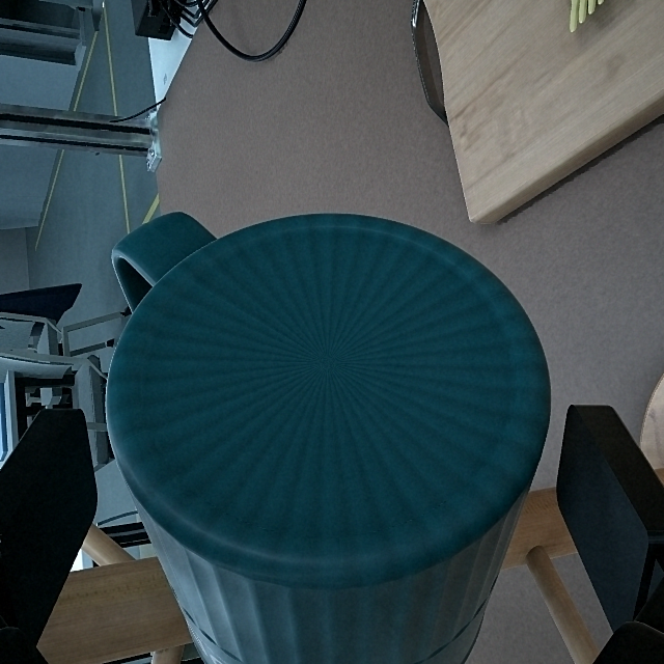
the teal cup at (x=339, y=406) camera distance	126mm
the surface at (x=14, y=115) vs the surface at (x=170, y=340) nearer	the surface at (x=170, y=340)
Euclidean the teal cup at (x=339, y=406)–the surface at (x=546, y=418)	34mm
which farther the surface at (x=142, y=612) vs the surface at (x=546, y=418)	the surface at (x=142, y=612)
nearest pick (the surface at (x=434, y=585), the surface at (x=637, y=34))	the surface at (x=434, y=585)
